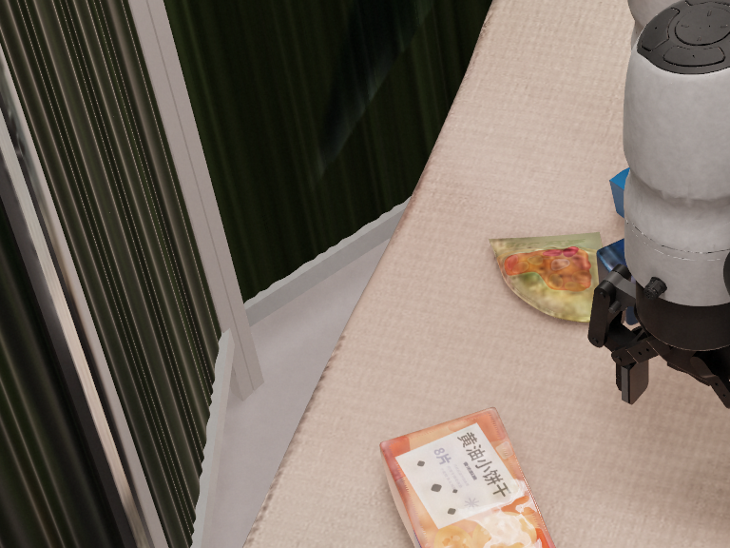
Operator: Which one is more in the foreground, the spot at [480, 498] or the spot at [728, 202]? Reply in plain English.
Robot: Of the spot at [480, 498] and the spot at [728, 202], the shallower in depth is the spot at [728, 202].
Operator: What distance separates the spot at [479, 498] from the camera? Round it. Reply in plain English.
Robot: The photo places the spot at [479, 498] at a depth of 1.6 m.
Operator: please estimate depth for the spot at [689, 288]
Round it. Reply in plain English.
Robot: The depth of the spot at [689, 288] is 1.2 m.
Operator: What's the distance from my viewpoint to the spot at [521, 294]? Round it. Reply in plain English.
Robot: The scene depth at the spot at [521, 294] is 1.8 m.
Operator: Compare the depth of the spot at [663, 80] and the spot at [428, 521]; which is closer to the camera? Reply in plain English.
Robot: From the camera's viewpoint, the closer of the spot at [663, 80] and the spot at [428, 521] is the spot at [663, 80].
